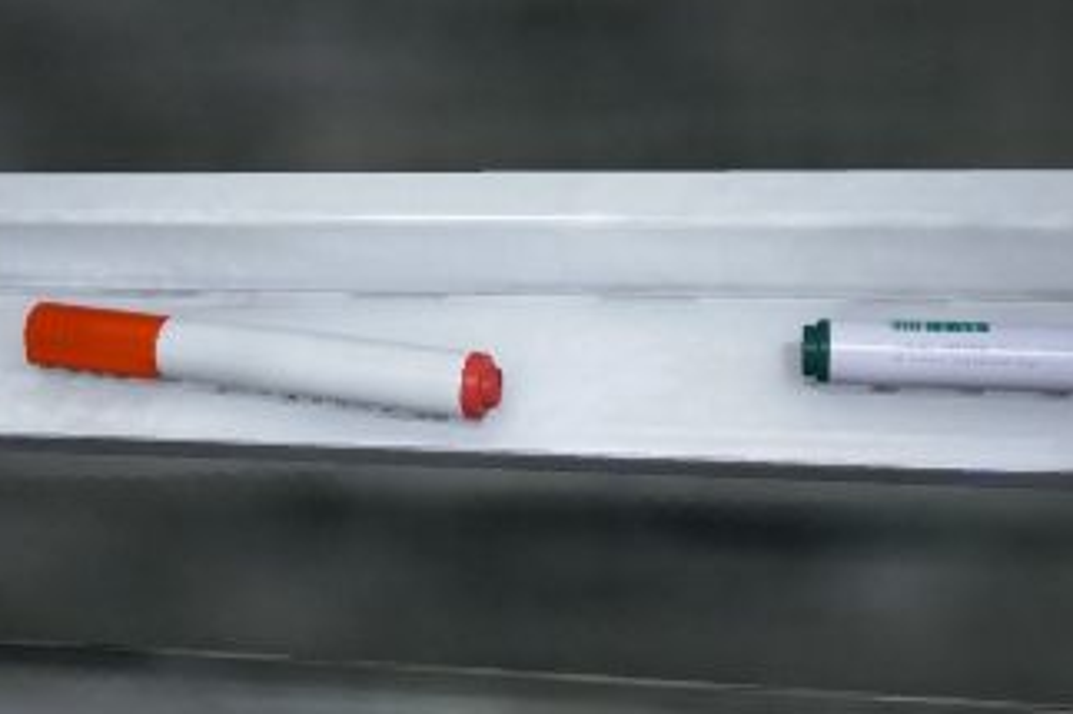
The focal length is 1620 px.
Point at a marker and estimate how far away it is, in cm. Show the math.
Location: (891, 340)
Opposite edges: (1022, 391), (1025, 322)
Apparent span = sqrt((1025 - 1022)^2 + (391 - 322)^2) = 69 px
Physical span: about 1.7 cm
Distance from the camera = focal length * physical span / apparent span = 1620 * 1.7 / 69 = 39.9 cm
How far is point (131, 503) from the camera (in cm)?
100.3
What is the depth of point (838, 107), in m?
0.747
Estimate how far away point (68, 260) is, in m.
0.485
